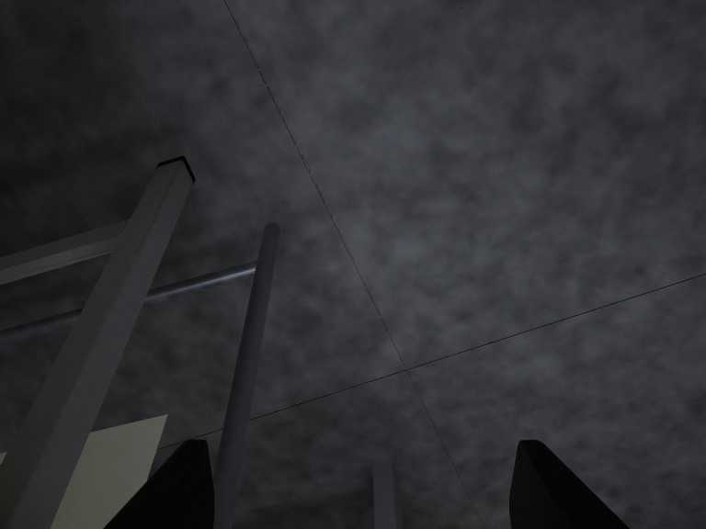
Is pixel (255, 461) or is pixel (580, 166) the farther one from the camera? Looks like pixel (255, 461).
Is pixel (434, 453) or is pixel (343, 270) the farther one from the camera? Looks like pixel (434, 453).
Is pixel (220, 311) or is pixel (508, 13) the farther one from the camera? Looks like pixel (220, 311).
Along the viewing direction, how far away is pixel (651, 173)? Its depth is about 106.8 cm.
